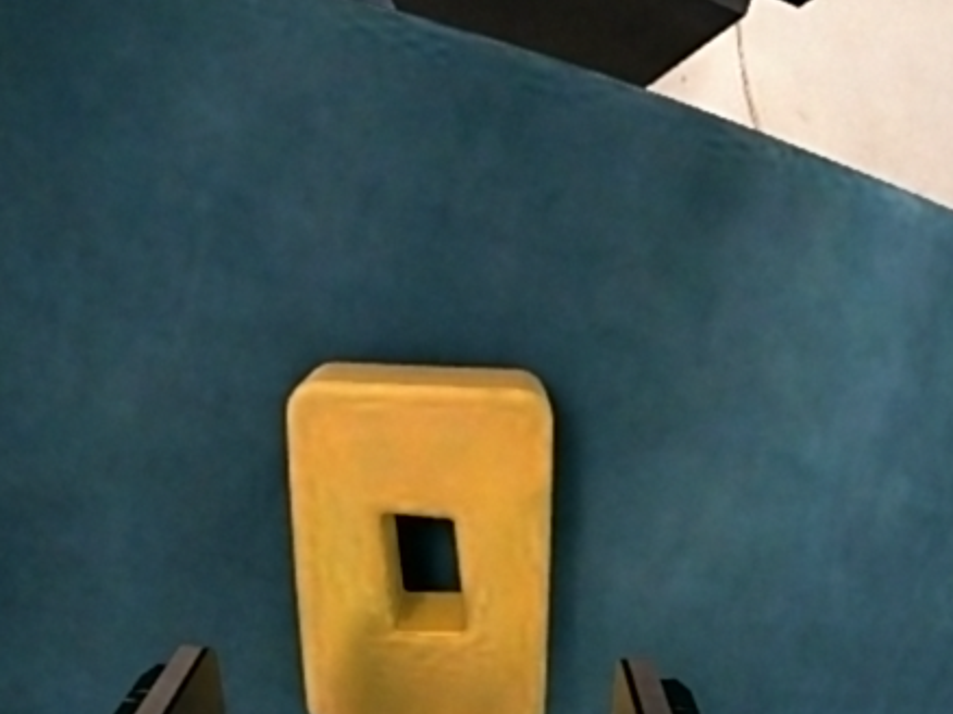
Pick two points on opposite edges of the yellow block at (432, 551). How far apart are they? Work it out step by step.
Real span ≈ 7.1 cm
Edge pixels: (293, 548), (549, 554)
Span in the image = √((549 − 293)² + (554 − 548)²) = 256 px
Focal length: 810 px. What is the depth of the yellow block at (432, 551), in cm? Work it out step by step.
Distance = focal length × real span / span in the image = 810 × 7.1 / 256 = 22.5 cm
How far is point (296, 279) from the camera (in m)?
0.24
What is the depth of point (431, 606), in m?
0.23
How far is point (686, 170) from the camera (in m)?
0.23
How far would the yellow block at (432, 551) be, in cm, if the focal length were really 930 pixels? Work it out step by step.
Distance = focal length × real span / span in the image = 930 × 7.1 / 256 = 25.8 cm
